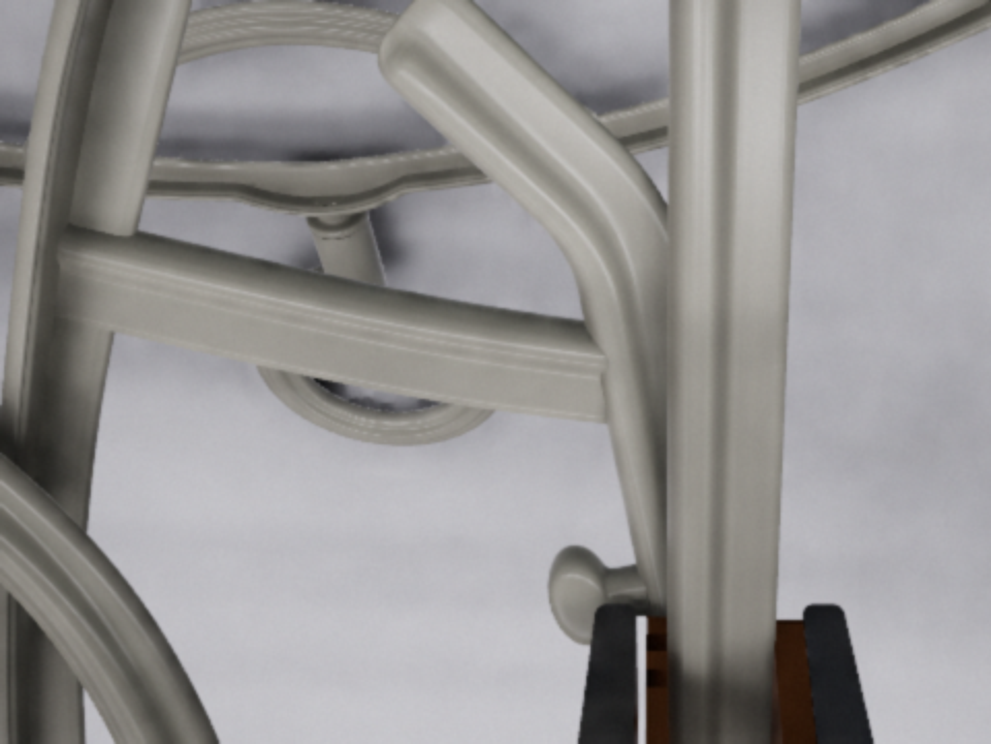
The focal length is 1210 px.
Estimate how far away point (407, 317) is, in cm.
10.9
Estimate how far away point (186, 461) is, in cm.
33.8
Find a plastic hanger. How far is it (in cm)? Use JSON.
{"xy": [748, 158], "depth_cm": 9.8}
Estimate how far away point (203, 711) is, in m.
0.12
